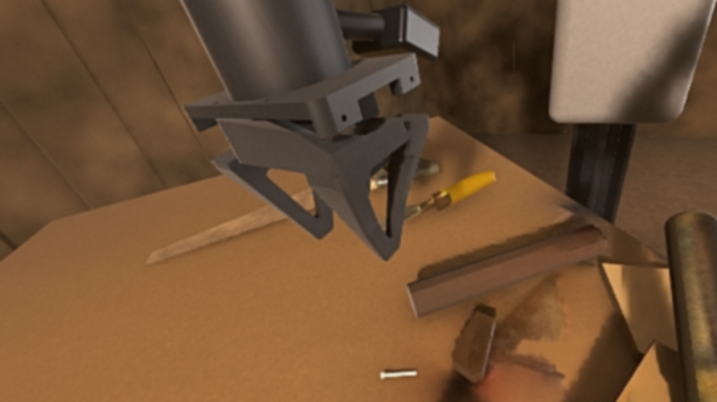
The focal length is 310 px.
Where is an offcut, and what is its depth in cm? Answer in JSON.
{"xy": [478, 333], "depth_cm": 28.5}
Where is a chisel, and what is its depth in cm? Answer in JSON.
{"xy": [468, 184], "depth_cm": 47.4}
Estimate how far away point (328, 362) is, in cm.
30.0
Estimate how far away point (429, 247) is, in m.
0.41
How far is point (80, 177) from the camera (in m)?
0.97
